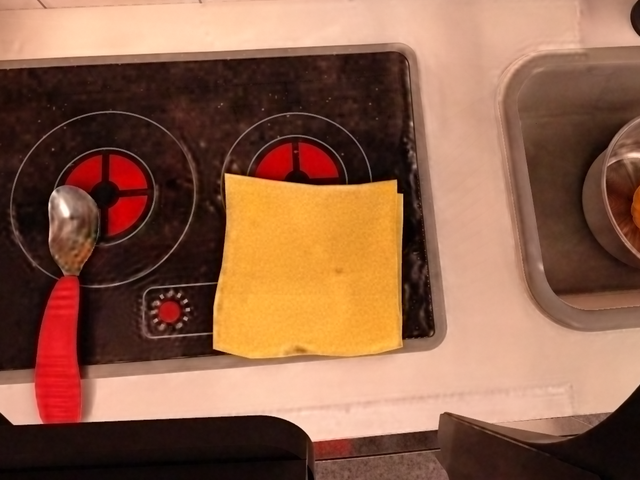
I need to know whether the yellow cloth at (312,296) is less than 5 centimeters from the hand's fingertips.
No

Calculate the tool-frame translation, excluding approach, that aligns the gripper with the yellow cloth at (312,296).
0.7 centimeters left and 2.2 centimeters down

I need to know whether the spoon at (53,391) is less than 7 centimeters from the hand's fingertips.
No

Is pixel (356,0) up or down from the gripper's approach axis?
Up

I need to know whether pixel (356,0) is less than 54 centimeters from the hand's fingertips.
Yes

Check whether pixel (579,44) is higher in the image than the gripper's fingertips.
Yes

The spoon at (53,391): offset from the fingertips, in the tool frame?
14.5 centimeters left, 5.8 centimeters down and 8.0 centimeters forward

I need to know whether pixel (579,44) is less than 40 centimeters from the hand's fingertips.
Yes

